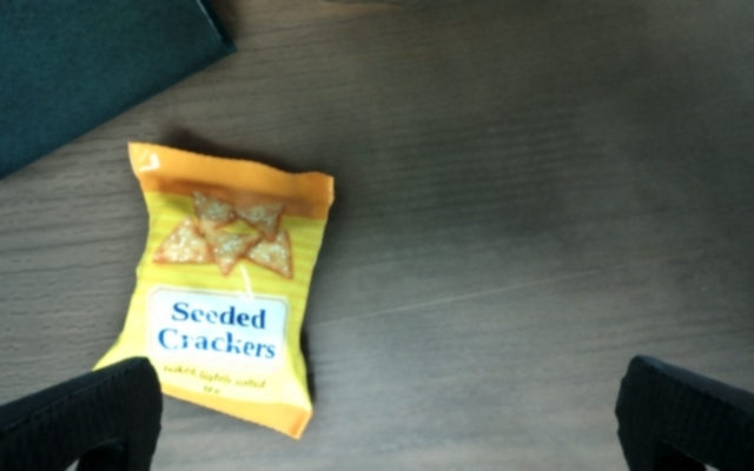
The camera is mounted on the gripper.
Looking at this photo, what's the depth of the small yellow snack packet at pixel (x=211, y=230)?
Looks like 0.148 m.

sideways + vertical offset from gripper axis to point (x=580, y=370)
It's 0.065 m right and 0.046 m down.

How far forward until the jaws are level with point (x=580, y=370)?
Roughly 0.066 m ahead of the tips.

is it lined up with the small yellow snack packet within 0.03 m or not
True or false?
false

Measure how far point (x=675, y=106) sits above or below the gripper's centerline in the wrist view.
Shift 0.033 m up to line up.

